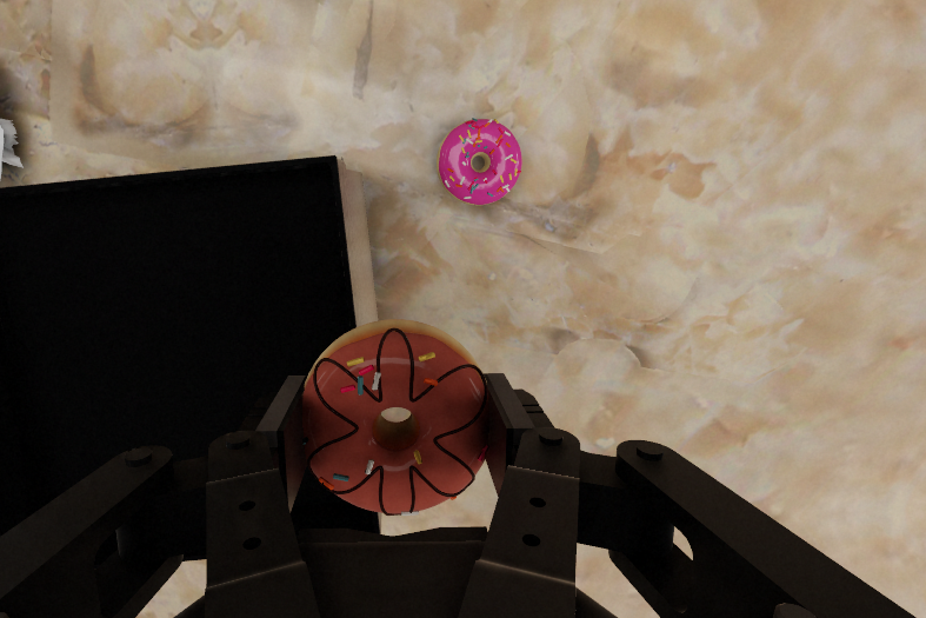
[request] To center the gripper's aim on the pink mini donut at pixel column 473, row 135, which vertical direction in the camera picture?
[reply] Up.
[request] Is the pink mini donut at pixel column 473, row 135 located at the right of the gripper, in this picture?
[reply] Yes.
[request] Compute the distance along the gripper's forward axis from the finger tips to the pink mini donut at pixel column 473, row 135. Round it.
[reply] 7 inches.
